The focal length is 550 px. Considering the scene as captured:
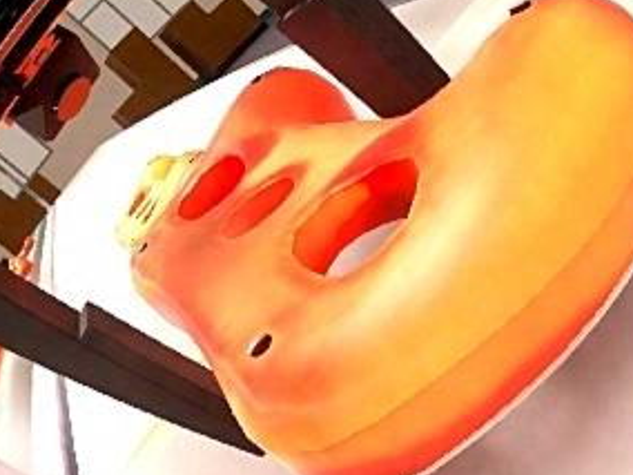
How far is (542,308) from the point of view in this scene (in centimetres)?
5.9

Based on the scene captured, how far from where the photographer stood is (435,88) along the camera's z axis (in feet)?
0.351

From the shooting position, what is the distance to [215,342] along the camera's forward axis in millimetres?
82

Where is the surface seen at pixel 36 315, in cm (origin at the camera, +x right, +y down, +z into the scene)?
(-4.6, 1.2, 8.1)

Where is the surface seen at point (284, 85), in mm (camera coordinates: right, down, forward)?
(-10, -45, 158)

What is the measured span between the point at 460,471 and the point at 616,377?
0.039m

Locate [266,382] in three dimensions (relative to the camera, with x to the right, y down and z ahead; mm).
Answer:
(-6, 17, 64)

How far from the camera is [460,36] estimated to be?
10.60 inches

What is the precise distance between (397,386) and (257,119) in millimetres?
110

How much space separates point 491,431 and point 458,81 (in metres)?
0.075

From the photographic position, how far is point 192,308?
0.317 feet

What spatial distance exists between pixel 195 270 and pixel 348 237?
32mm

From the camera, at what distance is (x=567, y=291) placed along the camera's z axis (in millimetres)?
60

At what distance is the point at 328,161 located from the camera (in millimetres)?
108

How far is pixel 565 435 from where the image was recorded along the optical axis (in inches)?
3.77

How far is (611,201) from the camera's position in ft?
0.199

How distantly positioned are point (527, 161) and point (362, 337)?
1.11 inches
